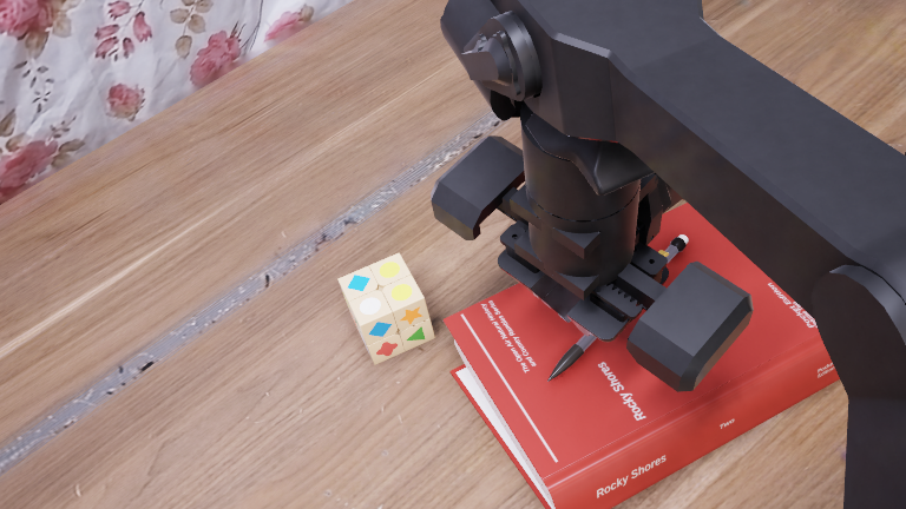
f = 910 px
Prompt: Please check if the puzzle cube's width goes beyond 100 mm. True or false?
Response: False

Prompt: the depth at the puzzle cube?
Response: About 637 mm.

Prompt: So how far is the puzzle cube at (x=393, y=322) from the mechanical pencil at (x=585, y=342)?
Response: Approximately 136 mm.

